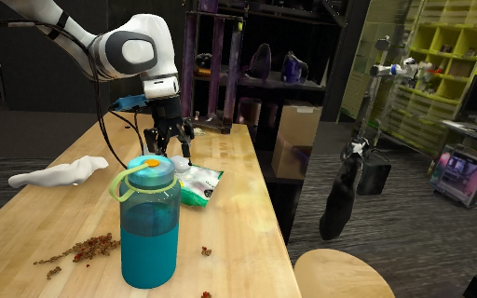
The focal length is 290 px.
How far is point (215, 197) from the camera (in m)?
0.753
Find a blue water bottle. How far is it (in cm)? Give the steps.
Pixel: (157, 205)
Edges: (120, 230), (178, 221)
Size in pixels = √((178 − 120)² + (230 − 221)²) = 59 px
True size ≈ 8.8 cm
Depth = focal length × true size / size in pixels = 290 × 8.8 / 59 = 43.3 cm
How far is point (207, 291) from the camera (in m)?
0.491
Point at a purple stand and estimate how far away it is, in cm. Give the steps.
Pixel: (233, 73)
Edges: (182, 62), (238, 69)
Size in pixels = √((238 − 182)² + (69 − 62)²) = 56 px
True size ≈ 22.1 cm
Depth = focal length × true size / size in pixels = 290 × 22.1 / 56 = 114.4 cm
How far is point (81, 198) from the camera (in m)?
0.673
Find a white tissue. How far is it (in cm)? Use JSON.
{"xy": [79, 175], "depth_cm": 69.7}
